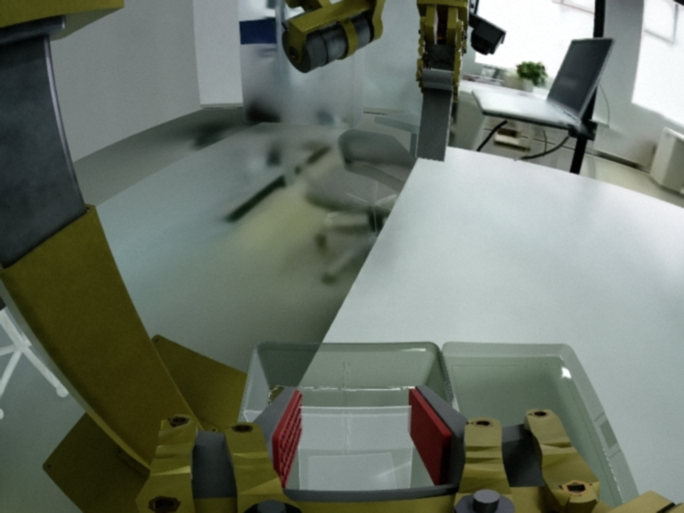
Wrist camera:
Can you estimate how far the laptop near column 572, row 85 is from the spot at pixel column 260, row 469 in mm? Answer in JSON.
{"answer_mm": 1050}
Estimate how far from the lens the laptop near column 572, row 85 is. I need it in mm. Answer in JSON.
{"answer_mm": 710}
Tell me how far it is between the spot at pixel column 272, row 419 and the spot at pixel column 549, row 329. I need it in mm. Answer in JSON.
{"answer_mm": 278}
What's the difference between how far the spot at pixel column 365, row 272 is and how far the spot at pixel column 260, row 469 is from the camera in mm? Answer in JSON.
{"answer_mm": 287}
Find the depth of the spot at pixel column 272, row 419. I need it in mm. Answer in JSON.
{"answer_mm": 104}
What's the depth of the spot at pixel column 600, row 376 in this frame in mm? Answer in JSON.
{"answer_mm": 226}
